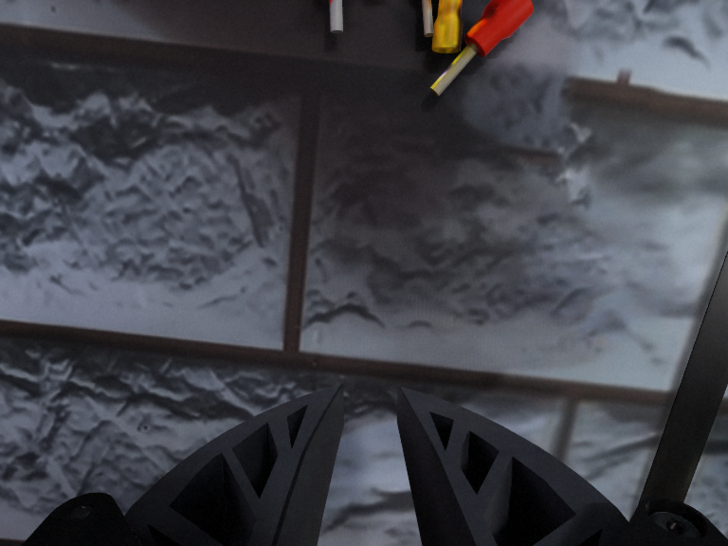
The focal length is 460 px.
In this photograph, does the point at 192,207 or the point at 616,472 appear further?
the point at 616,472

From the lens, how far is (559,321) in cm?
15.3

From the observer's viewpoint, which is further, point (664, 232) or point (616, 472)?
point (616, 472)

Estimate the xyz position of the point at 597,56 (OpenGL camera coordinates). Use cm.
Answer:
(6.8, 6.3, -13.4)

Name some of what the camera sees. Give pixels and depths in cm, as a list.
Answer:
- red ferrule [509, 15]: 12.2 cm
- yellow ferrule [447, 12]: 12.4 cm

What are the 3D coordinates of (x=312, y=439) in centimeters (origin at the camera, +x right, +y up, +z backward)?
(-0.9, -3.0, -8.2)

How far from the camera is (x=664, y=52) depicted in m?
0.134

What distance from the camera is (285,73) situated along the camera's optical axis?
5.30 inches

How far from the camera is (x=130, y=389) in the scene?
0.159m

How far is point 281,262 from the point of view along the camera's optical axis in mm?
148

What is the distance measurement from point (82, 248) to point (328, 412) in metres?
0.104

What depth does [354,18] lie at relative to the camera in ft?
0.430

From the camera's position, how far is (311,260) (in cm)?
14.8

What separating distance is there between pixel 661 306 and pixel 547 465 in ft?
0.347

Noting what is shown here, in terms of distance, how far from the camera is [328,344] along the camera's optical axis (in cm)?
15.5

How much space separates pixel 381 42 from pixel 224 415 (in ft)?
0.435

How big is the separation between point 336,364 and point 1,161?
123 mm
